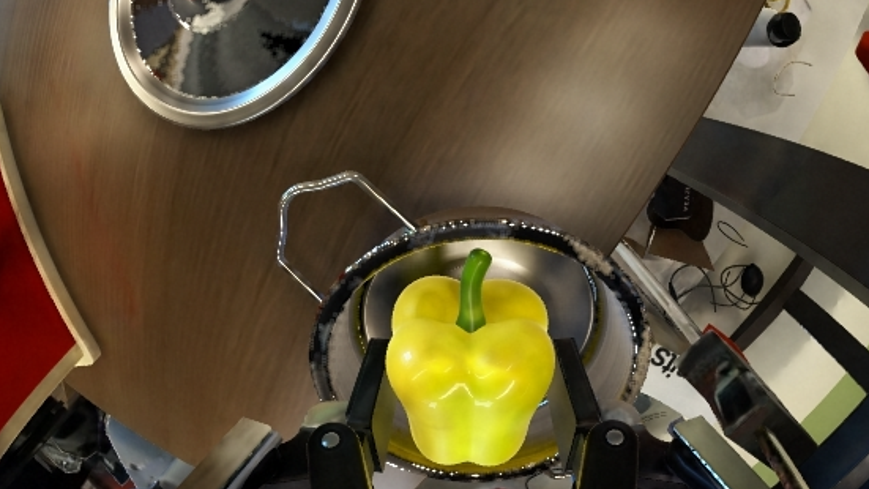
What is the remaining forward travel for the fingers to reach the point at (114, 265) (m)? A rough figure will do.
0.01 m
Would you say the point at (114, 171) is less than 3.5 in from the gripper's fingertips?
No
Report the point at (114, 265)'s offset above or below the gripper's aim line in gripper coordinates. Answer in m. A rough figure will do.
Up: 0.03 m
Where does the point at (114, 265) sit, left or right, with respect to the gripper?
Left
